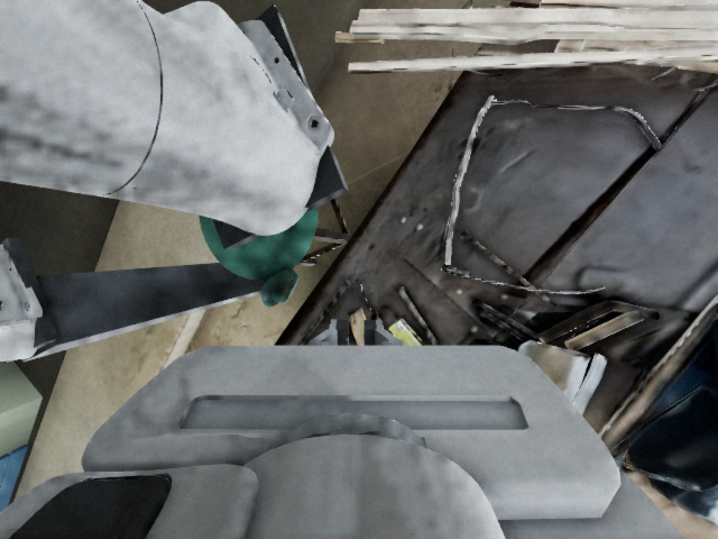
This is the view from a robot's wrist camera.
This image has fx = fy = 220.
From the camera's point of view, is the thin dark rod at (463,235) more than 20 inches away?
nope
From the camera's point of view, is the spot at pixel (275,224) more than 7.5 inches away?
yep
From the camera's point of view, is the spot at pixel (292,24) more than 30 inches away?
yep
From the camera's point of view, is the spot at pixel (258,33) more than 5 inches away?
yep
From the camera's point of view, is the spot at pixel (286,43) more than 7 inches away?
yep
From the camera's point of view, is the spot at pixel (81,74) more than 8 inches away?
nope
